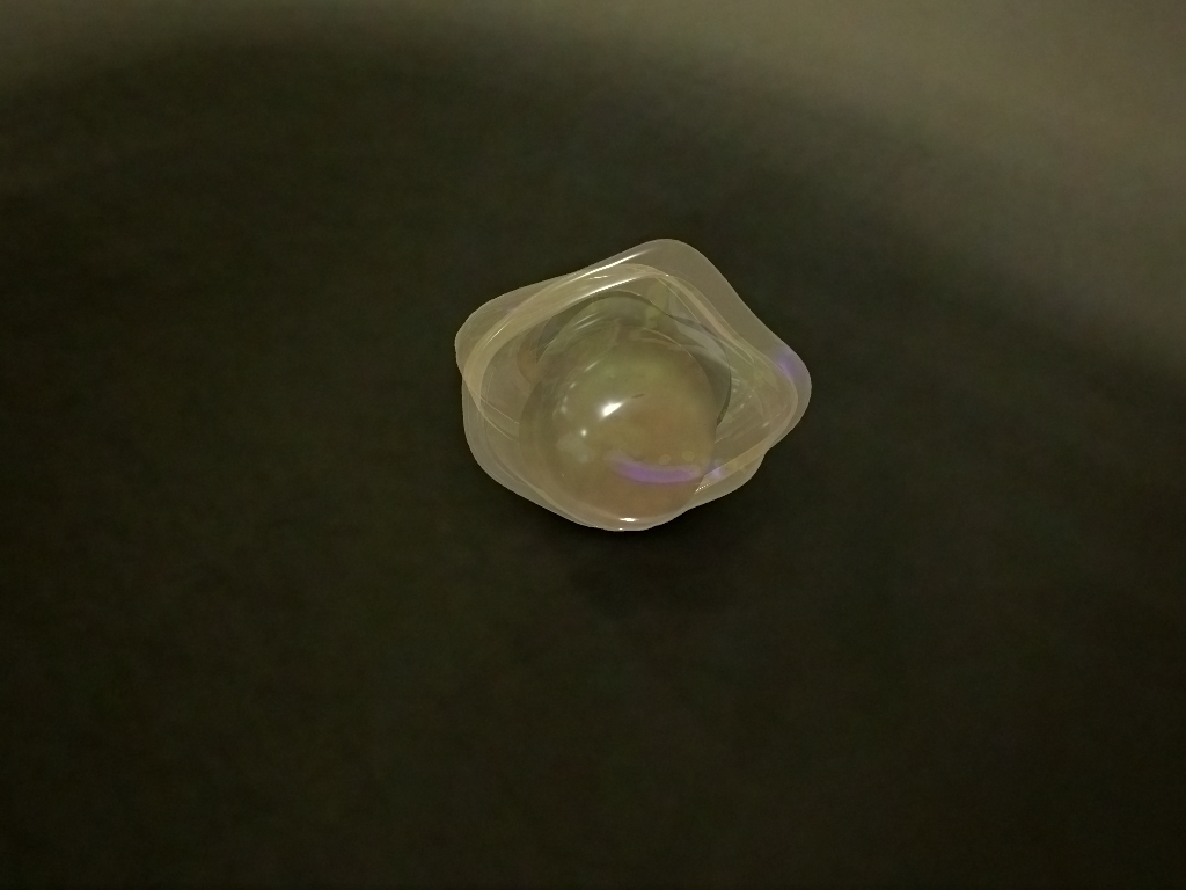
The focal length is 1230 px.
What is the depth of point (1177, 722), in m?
0.171
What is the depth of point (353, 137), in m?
0.199
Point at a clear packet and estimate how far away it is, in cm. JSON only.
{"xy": [634, 355], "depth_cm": 15.0}
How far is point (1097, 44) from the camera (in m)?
0.221
